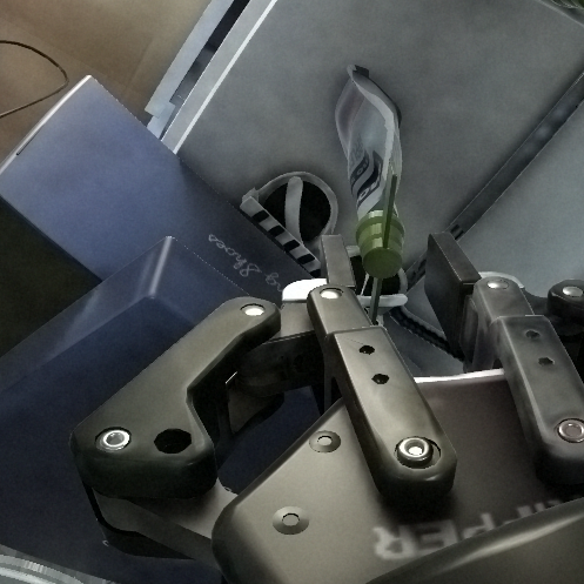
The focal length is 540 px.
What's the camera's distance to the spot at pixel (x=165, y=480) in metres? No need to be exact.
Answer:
About 0.08 m.
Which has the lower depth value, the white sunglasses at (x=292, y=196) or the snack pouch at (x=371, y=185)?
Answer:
The snack pouch.
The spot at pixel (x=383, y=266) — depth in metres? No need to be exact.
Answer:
About 0.17 m.
